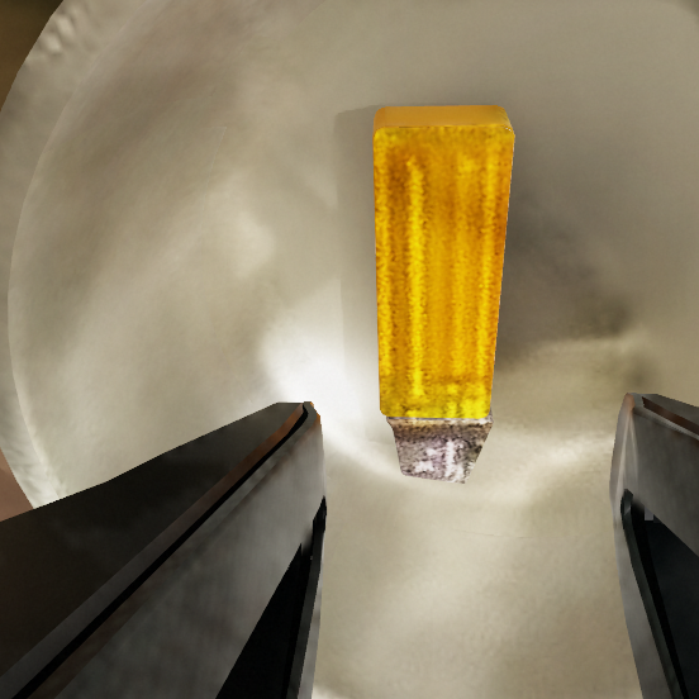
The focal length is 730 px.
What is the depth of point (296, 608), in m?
0.07
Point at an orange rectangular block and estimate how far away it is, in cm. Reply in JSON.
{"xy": [453, 304], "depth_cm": 14.0}
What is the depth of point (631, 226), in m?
0.14
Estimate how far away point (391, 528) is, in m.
0.18
